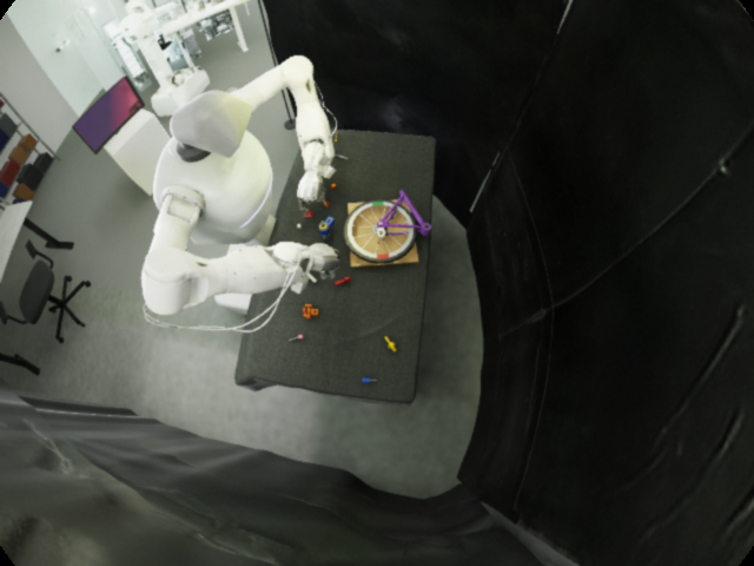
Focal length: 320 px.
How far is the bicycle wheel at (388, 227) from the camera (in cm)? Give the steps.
Physical size ≈ 32.1 cm
Edge pixels: (344, 231), (429, 224)
Size in pixels = √((429 − 344)² + (231 − 224)²) = 85 px
Depth = focal length × physical size / size in pixels = 320 × 32.1 / 85 = 120.8 cm
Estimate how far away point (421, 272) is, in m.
1.160
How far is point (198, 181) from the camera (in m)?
0.757
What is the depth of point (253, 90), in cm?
85.9
